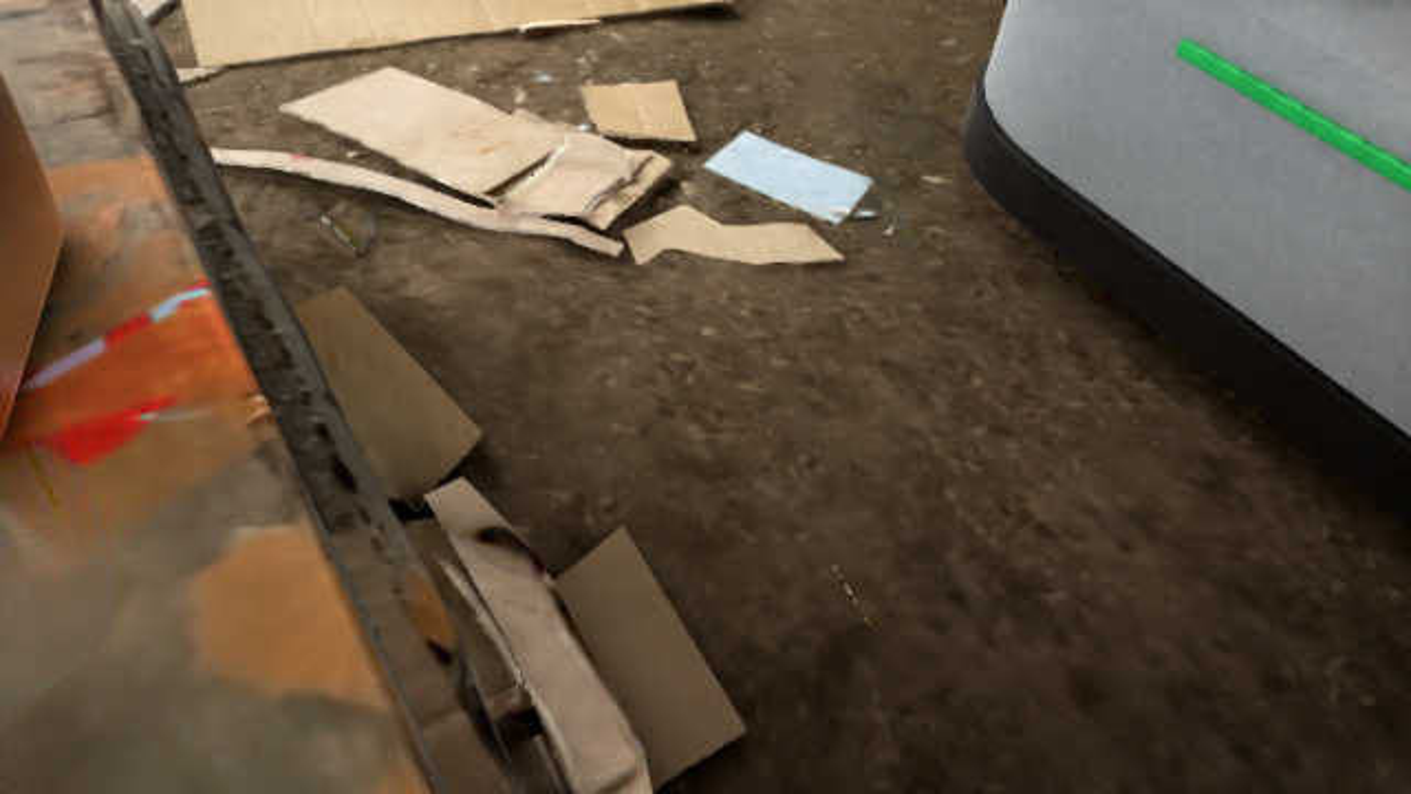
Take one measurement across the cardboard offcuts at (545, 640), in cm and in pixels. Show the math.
True size ≈ 2.9 cm
Endpoints: (512, 657), (575, 626)
Apparent size = √((575 - 512)² + (657 - 626)²) = 70 px
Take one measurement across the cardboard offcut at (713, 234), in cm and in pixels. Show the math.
True size ≈ 14.5 cm
Endpoints: (624, 234), (817, 234)
Apparent size = 817 - 624 = 193 px
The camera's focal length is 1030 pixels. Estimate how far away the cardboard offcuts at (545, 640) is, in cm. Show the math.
Distance from the camera = focal length · true size / apparent size = 1030 · 2.9 / 70 = 42.7 cm
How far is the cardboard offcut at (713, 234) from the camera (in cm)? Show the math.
Distance from the camera = focal length · true size / apparent size = 1030 · 14.5 / 193 = 77.4 cm
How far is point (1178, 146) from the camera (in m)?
0.61
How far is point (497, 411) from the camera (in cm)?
57.5
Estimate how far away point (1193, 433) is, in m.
0.65
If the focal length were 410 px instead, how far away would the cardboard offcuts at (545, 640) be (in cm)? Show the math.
Distance from the camera = focal length · true size / apparent size = 410 · 2.9 / 70 = 17.0 cm
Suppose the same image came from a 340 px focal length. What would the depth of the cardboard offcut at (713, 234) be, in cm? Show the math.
Distance from the camera = focal length · true size / apparent size = 340 · 14.5 / 193 = 25.5 cm
